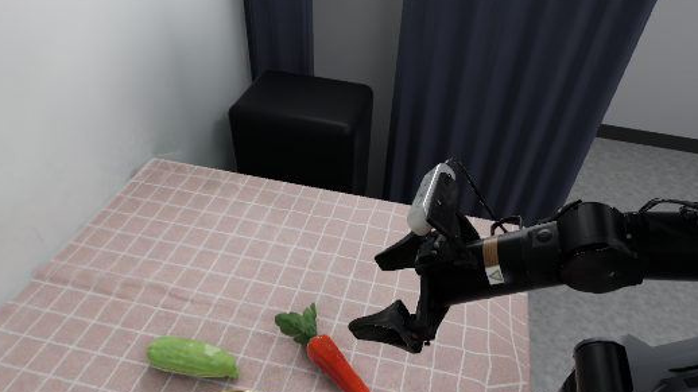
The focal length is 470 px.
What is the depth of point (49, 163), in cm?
75.9
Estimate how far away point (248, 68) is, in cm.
142.1
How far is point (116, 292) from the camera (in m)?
0.751
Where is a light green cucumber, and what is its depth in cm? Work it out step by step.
Position in the image: (200, 354)
Opposite edges: (146, 350), (235, 364)
Size in pixels = sqrt((235 - 146)**2 + (364 - 350)**2) = 90 px
Real size ~ 12.0 cm
Depth = focal length * real size / size in pixels = 470 * 12.0 / 90 = 62.7 cm
